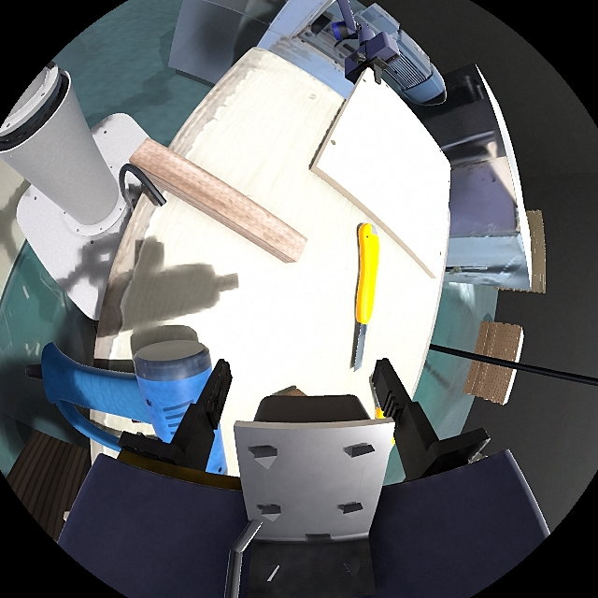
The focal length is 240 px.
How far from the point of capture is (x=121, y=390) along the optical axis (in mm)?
161

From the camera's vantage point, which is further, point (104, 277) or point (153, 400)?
point (104, 277)

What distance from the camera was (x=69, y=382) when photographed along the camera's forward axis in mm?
139

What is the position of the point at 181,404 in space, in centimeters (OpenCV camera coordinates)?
(-9.7, 8.7, 16.7)

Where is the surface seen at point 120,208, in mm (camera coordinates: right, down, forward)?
(-559, -282, 556)

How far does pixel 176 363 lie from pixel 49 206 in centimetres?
82.6

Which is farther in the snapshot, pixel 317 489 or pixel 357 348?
pixel 357 348

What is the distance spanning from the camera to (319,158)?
28.0cm

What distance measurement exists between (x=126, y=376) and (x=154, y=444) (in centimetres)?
16.1

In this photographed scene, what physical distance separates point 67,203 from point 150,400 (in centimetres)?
52.9

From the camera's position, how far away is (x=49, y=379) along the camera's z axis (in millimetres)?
128

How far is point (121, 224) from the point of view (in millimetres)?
569

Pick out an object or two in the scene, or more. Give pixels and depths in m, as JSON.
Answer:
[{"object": "blue heat gun", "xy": [168, 363], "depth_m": 0.163}, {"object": "brown wooden block", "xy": [251, 217], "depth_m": 0.227}, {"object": "utility knife", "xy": [369, 258], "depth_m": 0.331}, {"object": "pale square wooden board", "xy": [401, 188], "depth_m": 0.366}]

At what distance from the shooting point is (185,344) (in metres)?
0.207

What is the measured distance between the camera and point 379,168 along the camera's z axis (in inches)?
13.20

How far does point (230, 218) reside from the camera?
21.6 centimetres

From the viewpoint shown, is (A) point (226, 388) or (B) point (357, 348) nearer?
(A) point (226, 388)

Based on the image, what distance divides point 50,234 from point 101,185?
1.021 feet
